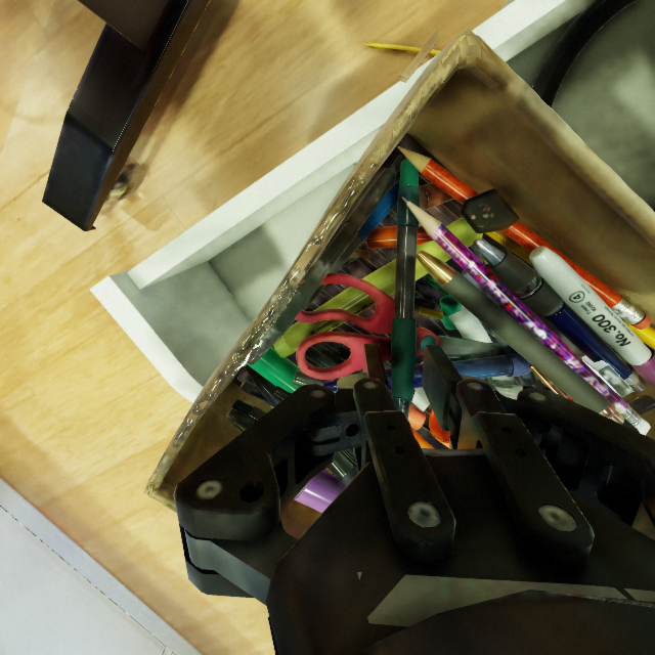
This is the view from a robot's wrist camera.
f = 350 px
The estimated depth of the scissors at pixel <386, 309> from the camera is 17 centimeters.
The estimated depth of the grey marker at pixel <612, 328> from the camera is 17 centimeters.
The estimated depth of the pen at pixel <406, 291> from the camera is 17 centimeters.
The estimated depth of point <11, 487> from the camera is 89 centimeters.
